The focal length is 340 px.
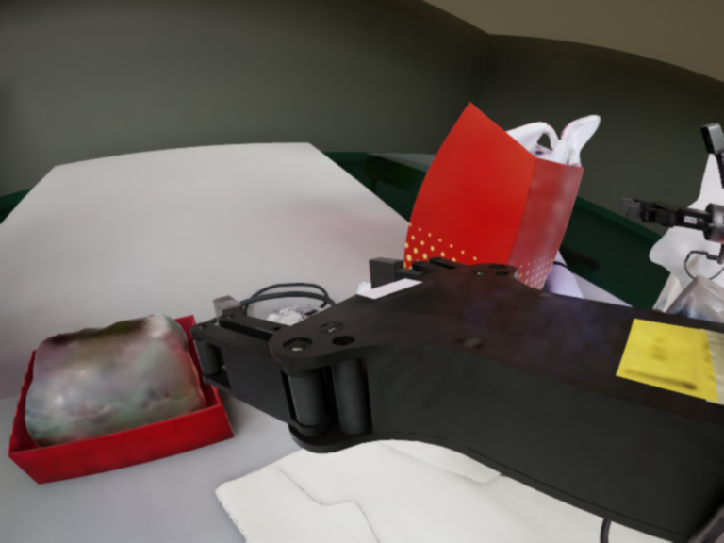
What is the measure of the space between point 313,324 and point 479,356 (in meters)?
0.040

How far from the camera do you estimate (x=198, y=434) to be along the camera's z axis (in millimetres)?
247

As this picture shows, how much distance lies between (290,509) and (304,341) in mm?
225

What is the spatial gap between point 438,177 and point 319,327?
40.0 cm

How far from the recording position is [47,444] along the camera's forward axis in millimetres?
166

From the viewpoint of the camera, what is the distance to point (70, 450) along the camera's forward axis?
0.175 meters

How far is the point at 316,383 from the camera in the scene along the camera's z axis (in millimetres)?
69

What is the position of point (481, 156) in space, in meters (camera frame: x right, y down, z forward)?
(0.142, -0.137, 0.373)

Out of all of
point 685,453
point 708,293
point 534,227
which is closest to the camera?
point 685,453

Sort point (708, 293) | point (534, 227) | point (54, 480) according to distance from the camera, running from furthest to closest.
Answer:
point (534, 227) > point (708, 293) > point (54, 480)

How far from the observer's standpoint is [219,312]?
0.113 m

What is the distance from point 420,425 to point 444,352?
0.020 metres

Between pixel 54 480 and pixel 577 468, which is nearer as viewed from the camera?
pixel 577 468

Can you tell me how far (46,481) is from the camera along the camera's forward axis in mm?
166

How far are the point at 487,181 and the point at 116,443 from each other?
463mm

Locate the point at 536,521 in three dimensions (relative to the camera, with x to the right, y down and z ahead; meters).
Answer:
(0.151, 0.216, 0.210)

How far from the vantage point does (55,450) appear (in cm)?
16.5

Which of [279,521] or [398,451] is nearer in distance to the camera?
[279,521]

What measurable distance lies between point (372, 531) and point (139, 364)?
0.239 meters

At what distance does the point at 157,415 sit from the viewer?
0.749 feet

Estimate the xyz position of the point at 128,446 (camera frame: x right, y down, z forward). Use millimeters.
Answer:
(-193, 144, 209)

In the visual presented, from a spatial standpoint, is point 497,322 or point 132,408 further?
point 132,408

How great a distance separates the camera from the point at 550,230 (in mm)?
421
